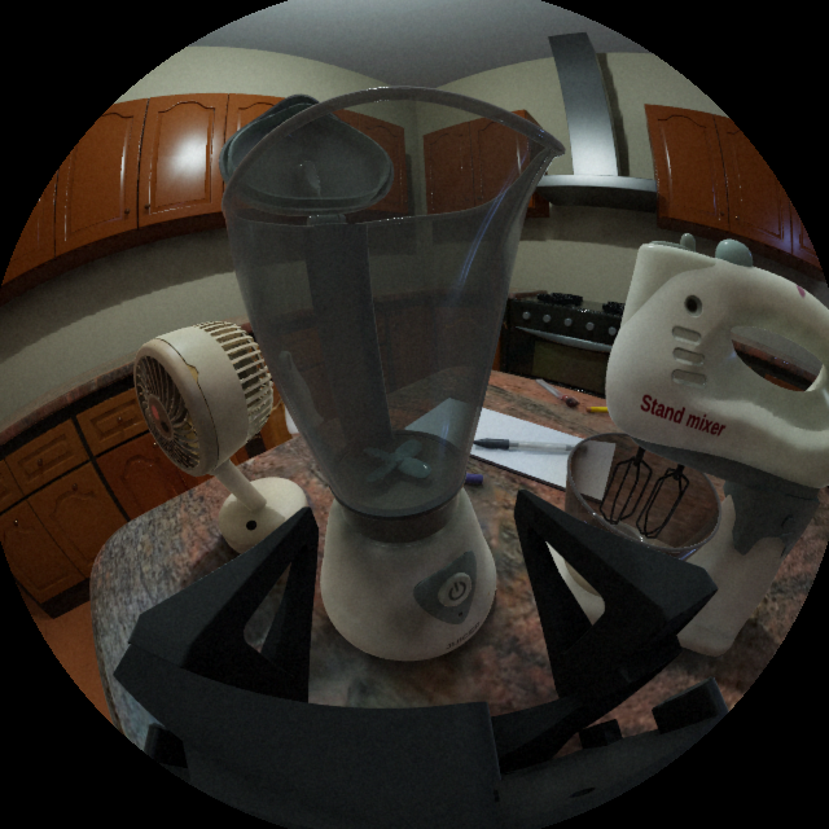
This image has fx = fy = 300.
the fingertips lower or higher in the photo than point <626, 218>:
lower
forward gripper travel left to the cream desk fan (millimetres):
25
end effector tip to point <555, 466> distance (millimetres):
199
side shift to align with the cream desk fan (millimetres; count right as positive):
-102
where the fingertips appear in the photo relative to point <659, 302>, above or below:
below
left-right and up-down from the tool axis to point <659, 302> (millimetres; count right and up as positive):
+94, +84
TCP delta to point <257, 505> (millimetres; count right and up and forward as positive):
-113, -64, +67
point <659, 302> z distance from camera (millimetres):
81
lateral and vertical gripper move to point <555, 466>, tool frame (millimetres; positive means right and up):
+139, -77
